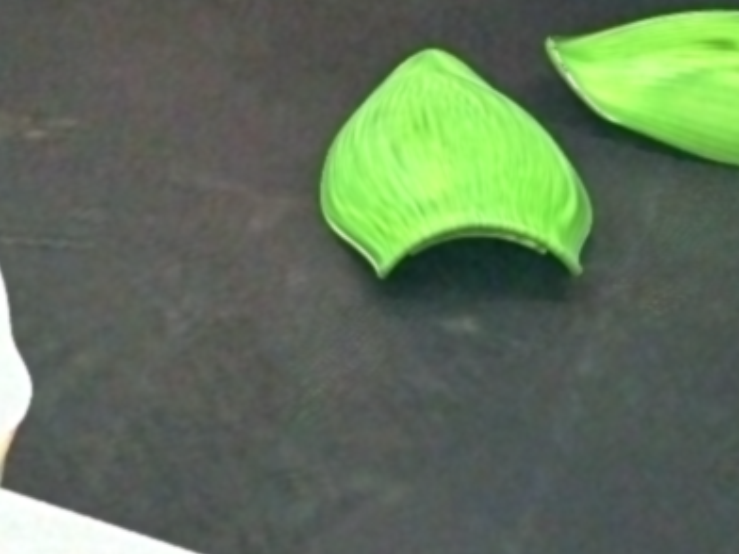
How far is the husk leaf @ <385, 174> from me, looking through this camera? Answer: 488 millimeters, roughly.
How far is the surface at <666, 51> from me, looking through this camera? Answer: 513 millimeters, roughly.
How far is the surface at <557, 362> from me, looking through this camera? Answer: 465 millimeters, roughly.
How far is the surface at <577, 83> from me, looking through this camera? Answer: 515 millimeters, roughly.
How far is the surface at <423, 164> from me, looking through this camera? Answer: 487 millimeters, roughly.
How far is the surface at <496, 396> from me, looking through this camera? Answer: 459 millimeters, roughly.
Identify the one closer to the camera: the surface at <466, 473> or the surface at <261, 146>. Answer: The surface at <466, 473> is the nearer one.
